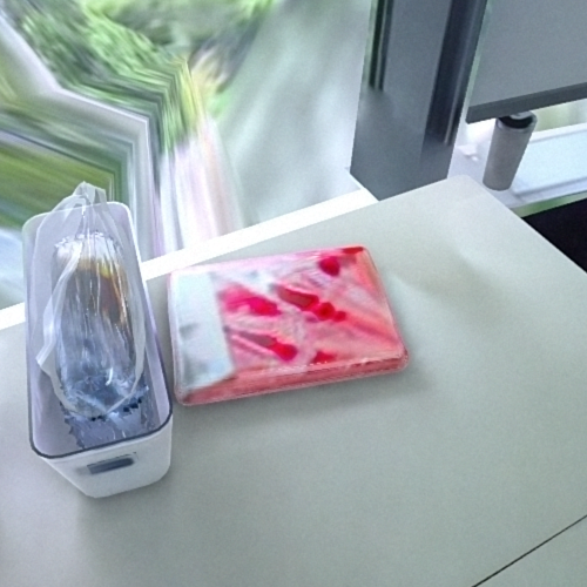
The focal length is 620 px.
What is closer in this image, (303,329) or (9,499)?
(9,499)

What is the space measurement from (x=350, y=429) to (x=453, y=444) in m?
0.088

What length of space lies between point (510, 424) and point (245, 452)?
9.09 inches

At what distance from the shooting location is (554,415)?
1.795 ft

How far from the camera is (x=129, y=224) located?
582mm

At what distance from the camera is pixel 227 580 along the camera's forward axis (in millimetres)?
445

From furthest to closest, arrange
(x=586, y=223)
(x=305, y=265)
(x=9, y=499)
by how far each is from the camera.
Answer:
(x=586, y=223) → (x=305, y=265) → (x=9, y=499)

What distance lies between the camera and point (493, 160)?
1.275 metres

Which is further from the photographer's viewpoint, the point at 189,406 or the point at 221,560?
the point at 189,406

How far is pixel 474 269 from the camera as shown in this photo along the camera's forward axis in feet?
2.210

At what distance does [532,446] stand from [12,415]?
0.450 metres

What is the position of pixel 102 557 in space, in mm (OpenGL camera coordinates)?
(-142, -196, -455)

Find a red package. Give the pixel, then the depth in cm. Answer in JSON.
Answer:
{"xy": [245, 315], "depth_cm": 58.6}

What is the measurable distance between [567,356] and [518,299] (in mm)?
79

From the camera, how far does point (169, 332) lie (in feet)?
1.986

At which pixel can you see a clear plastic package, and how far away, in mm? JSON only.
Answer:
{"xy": [82, 243], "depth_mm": 478}

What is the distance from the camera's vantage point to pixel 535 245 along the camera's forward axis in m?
0.701

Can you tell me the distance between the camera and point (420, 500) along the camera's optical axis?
49.0 cm

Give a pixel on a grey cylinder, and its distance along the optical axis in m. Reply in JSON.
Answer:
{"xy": [499, 162], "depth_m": 1.268}

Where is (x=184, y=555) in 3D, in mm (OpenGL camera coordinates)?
(-81, -195, -457)
